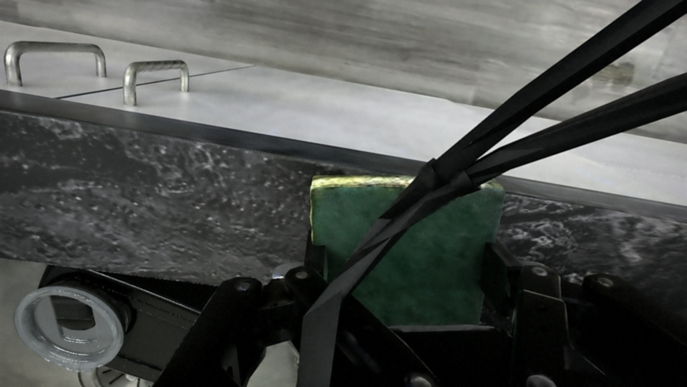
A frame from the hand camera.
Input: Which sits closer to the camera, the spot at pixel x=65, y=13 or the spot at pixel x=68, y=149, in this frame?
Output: The spot at pixel x=68, y=149.
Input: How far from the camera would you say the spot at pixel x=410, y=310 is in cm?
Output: ~16.3cm.
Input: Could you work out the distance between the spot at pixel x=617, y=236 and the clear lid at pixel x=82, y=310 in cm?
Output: ~40.3cm.
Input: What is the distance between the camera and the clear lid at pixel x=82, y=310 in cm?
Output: ~31.0cm.
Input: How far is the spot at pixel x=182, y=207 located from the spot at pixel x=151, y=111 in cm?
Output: ~10.6cm.
